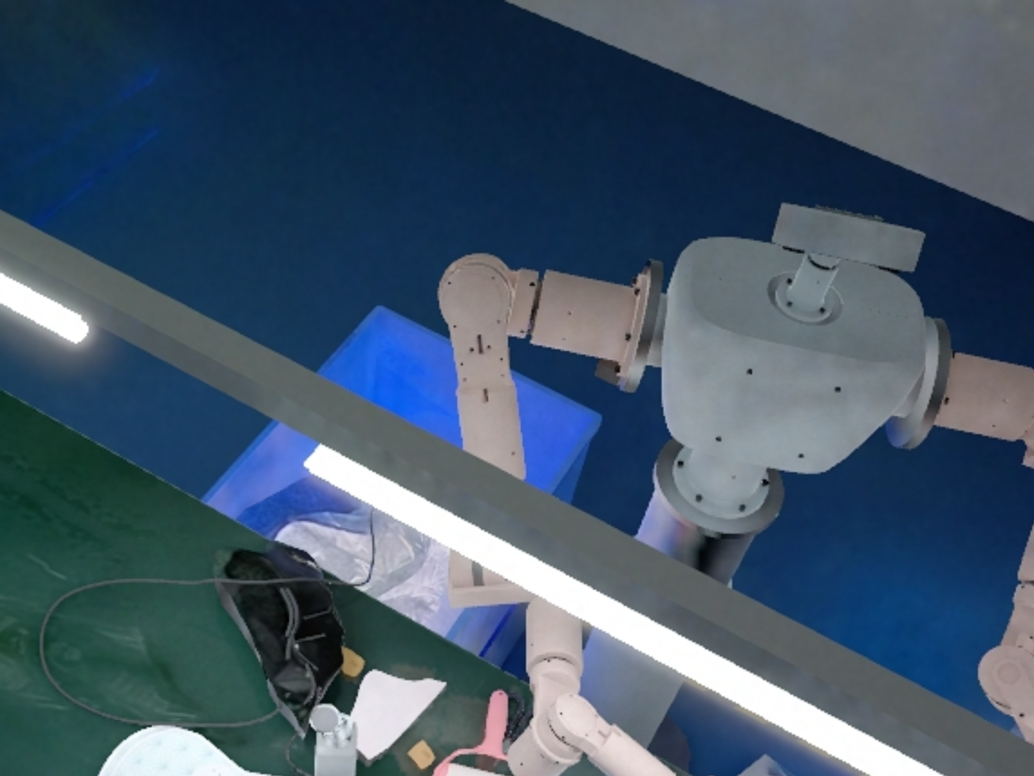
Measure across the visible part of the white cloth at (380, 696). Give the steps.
Actual size ~ 9.3 cm
Endpoints: (363, 681), (410, 723)
Size in pixels = sqrt((410 - 363)**2 + (723 - 681)**2) = 63 px
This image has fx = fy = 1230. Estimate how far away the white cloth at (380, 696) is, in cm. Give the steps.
Distance = focal length * actual size / size in pixels = 1230 * 9.3 / 63 = 181.6 cm
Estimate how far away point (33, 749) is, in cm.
170.5
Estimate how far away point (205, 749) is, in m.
1.721
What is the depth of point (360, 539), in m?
2.176
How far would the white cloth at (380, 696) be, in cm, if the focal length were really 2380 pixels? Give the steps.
Distance = focal length * actual size / size in pixels = 2380 * 9.3 / 63 = 351.3 cm
